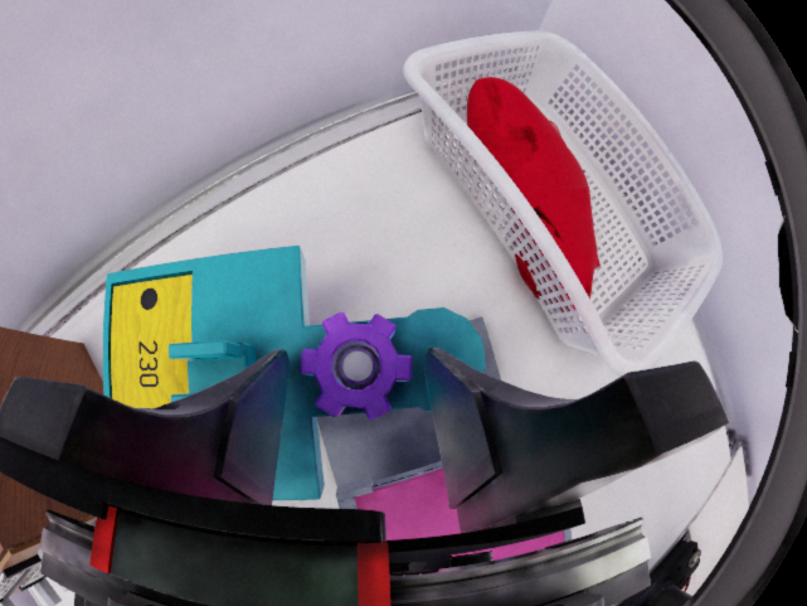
What's the along-axis gap between the gripper tips and the white basket at pixel (552, 64)?
(A) 77 cm
(B) 35 cm
B
fingertips to the point at (263, 245), forward component along the gripper's pointing direction only?
(A) 30 cm
(B) 18 cm
B
In this image, how far are the gripper's fingertips from the point at (643, 281)?
(A) 105 cm
(B) 39 cm
(C) 174 cm
(D) 64 cm
B
How far away is the point at (280, 211) from the hand's fingertips?
(A) 40 cm
(B) 14 cm
(C) 68 cm
(D) 24 cm
D
